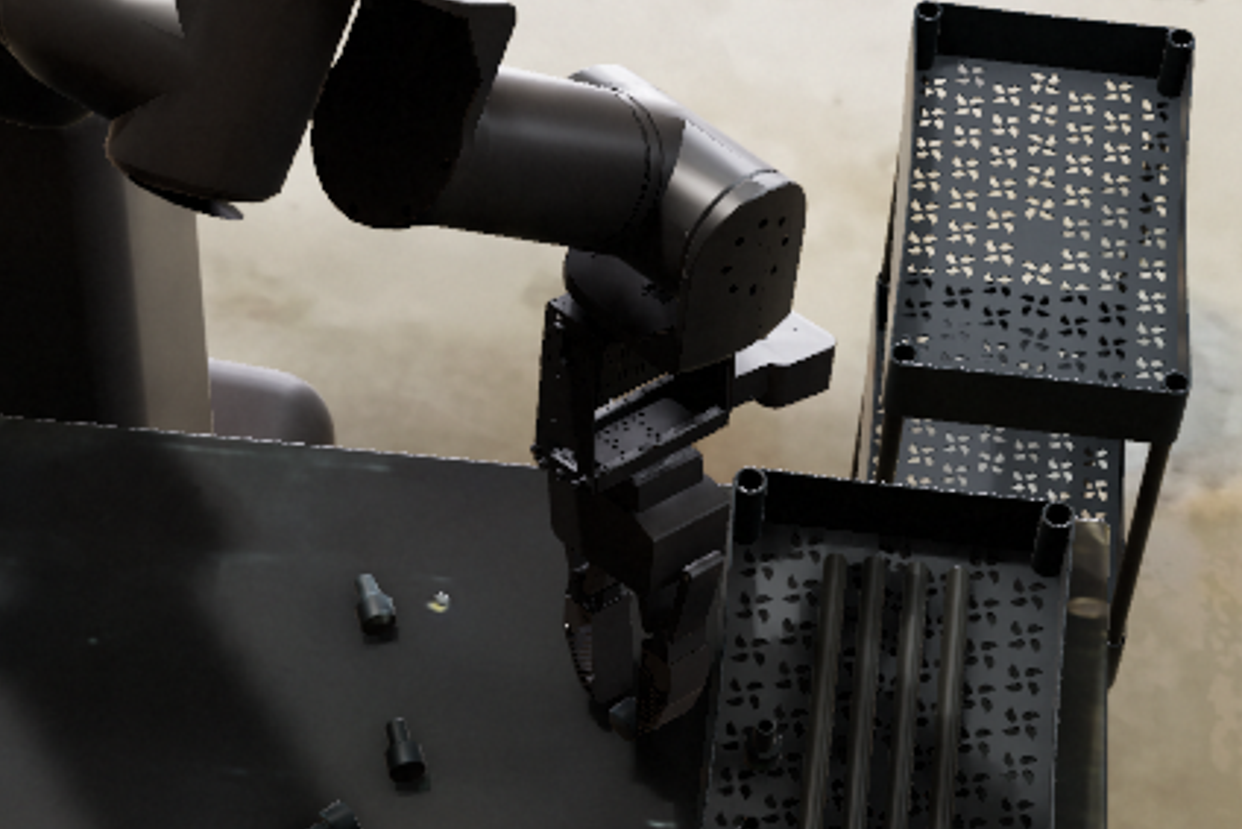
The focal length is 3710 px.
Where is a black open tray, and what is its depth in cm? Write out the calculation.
Position in the image: (760, 496)
Edges: (703, 743), (1054, 781)
Size in the image = sqrt((1054 - 703)^2 + (781 - 743)^2) = 353 px
Physical size: about 19.7 cm
Distance = focal length * physical size / size in the image = 3710 * 19.7 / 353 = 207.0 cm
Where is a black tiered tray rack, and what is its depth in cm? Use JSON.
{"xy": [941, 33], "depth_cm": 248.7}
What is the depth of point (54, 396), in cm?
229.8
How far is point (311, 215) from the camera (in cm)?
315.4
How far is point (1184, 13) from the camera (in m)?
3.39
